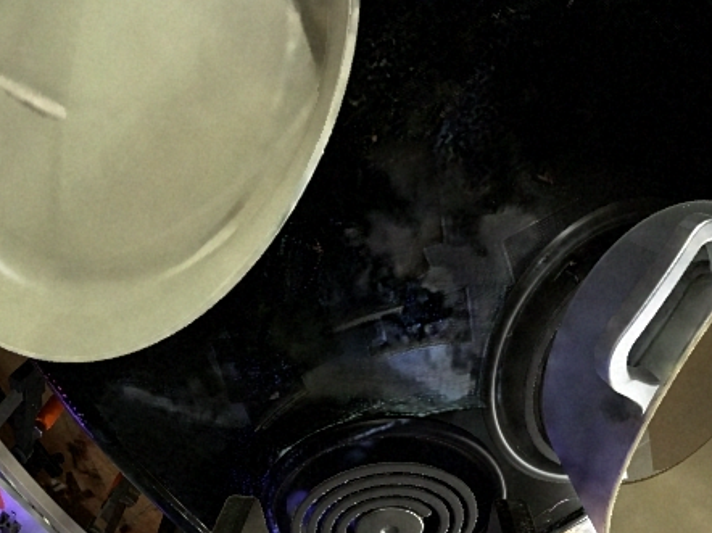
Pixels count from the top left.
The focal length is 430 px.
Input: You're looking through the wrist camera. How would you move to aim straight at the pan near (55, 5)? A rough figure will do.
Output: Approximately 18 cm to the left and 17 cm up.
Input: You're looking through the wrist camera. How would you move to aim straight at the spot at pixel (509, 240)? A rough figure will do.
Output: Approximately 7 cm to the right and 2 cm up.
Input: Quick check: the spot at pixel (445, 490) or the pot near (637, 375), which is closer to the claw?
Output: It would be the pot near (637, 375).
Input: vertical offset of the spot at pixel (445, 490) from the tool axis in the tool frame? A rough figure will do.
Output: The gripper's vertical error to the spot at pixel (445, 490), expressed in its own frame, is 16 cm down.
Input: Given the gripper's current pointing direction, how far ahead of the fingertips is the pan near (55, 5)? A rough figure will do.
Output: About 12 cm along the axis.
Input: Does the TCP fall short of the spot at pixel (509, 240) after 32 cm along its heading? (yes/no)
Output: no
